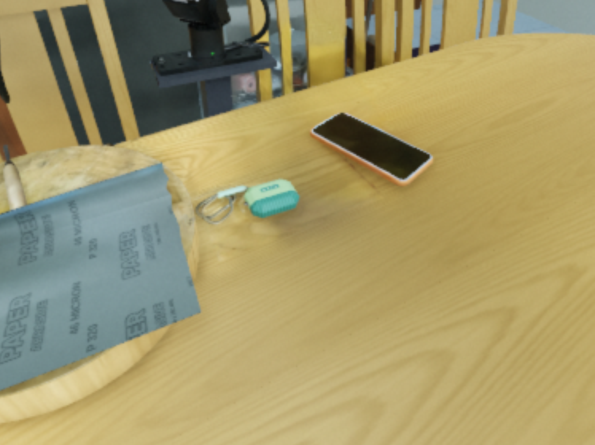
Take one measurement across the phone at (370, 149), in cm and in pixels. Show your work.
True size ≈ 16.4 cm
Edges: (319, 124), (420, 173)
Size in pixels = √((420 - 319)² + (173 - 124)²) = 112 px
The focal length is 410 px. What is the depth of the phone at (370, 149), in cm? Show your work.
Distance = focal length · true size / size in pixels = 410 · 16.4 / 112 = 60.0 cm
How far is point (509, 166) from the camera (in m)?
0.56
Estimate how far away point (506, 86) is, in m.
0.73
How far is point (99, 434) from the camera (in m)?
0.31
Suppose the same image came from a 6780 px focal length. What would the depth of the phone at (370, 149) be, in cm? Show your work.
Distance = focal length · true size / size in pixels = 6780 · 16.4 / 112 = 992.8 cm
